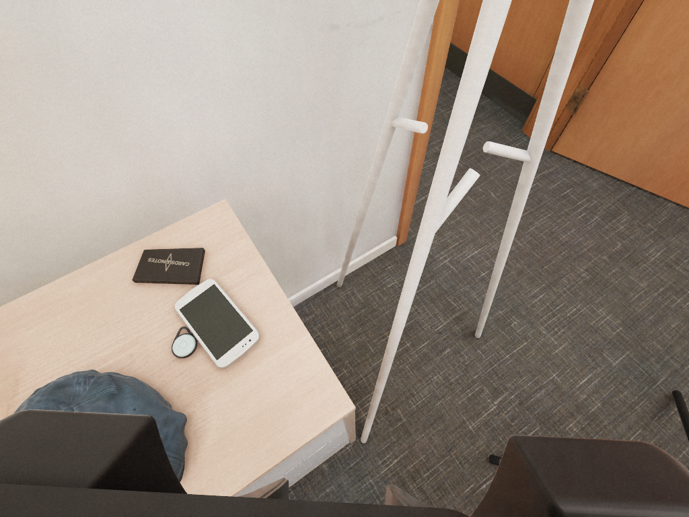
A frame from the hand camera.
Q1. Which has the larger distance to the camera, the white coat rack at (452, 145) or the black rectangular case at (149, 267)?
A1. black rectangular case

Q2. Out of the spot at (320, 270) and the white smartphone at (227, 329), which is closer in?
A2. white smartphone at (227, 329)

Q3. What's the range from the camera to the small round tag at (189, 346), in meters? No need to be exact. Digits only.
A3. 0.47

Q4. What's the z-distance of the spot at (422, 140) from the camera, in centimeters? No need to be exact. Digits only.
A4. 91

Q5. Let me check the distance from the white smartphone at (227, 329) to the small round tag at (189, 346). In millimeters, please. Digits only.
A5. 53

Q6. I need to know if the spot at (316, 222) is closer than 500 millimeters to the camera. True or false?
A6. False

